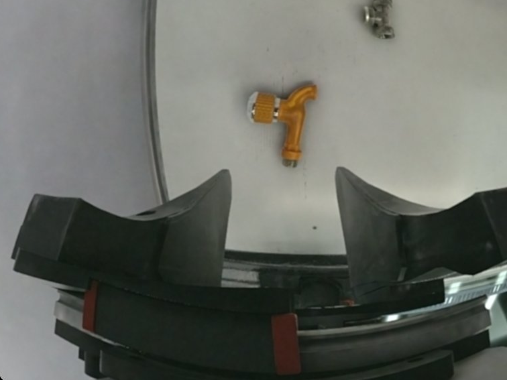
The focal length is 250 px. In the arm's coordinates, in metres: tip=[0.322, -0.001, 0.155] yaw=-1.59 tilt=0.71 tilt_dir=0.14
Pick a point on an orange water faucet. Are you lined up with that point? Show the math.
Orange water faucet: at (260, 103)
Spot straight below the gripper: (301, 132)
Error right in the picture: about -0.046 m
Error up in the picture: about 0.039 m
Picture right, in the arm's axes = (cos(yaw), sin(yaw)) = (cos(-1.59), sin(-1.59)) = (-0.019, -1.000)
Picture up, in the arm's axes = (-sin(yaw), cos(yaw)) = (1.000, -0.019)
Move = error right * picture right + error up * picture up = -0.046 * (-0.019, -1.000) + 0.039 * (1.000, -0.019) = (0.040, 0.045) m
Goal = tip + move = (0.322, -0.001) + (0.040, 0.045) = (0.362, 0.044) m
Distance to move = sqrt(0.040^2 + 0.045^2) = 0.060 m
Lined up (within 0.02 m)? 0.060 >= 0.02, so no
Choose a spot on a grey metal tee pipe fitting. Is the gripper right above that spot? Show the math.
Grey metal tee pipe fitting: at (372, 17)
Spot straight below the gripper: (301, 132)
Error right in the picture: about 0.094 m
Error up in the picture: about 0.146 m
Picture right, in the arm's axes = (cos(yaw), sin(yaw)) = (cos(-1.59), sin(-1.59)) = (-0.019, -1.000)
Picture up, in the arm's axes = (-sin(yaw), cos(yaw)) = (1.000, -0.019)
Move = error right * picture right + error up * picture up = 0.094 * (-0.019, -1.000) + 0.146 * (1.000, -0.019) = (0.144, -0.097) m
Goal = tip + move = (0.322, -0.001) + (0.144, -0.097) = (0.466, -0.098) m
Distance to move = sqrt(0.144^2 + (-0.097)^2) = 0.174 m
Lined up (within 0.02 m)? 0.174 >= 0.02, so no
